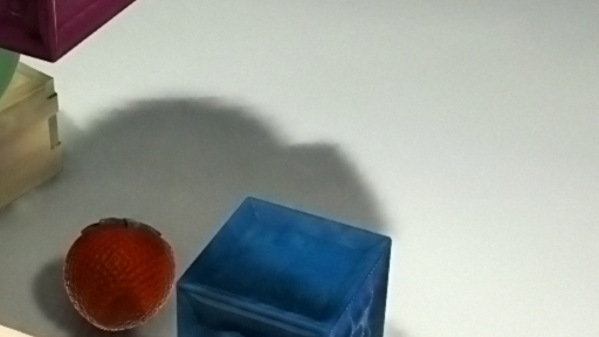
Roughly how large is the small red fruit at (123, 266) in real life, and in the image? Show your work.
Real size: about 4.7 cm
Edge pixels: (78, 312), (159, 231)
Size in pixels = sqrt((159 - 78)^2 + (312 - 231)^2) = 115 px
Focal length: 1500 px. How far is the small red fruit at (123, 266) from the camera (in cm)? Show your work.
Depth = focal length * real size / size in pixels = 1500 * 4.7 / 115 = 61.3 cm
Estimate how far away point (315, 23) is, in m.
0.829
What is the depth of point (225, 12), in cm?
84.2
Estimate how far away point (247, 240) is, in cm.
50.7
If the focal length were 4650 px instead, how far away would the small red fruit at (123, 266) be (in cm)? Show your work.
Depth = focal length * real size / size in pixels = 4650 * 4.7 / 115 = 190.0 cm
